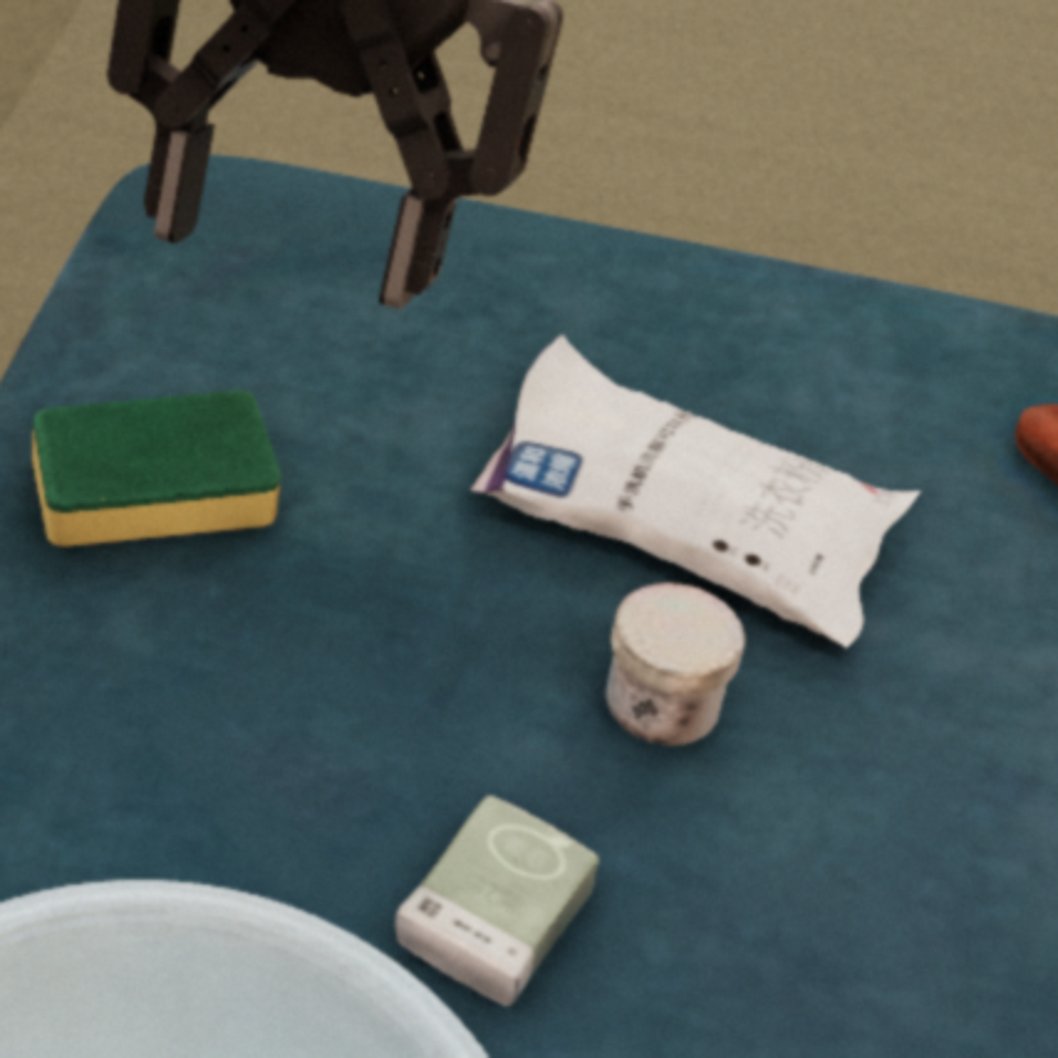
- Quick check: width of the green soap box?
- roughly 2.2 in
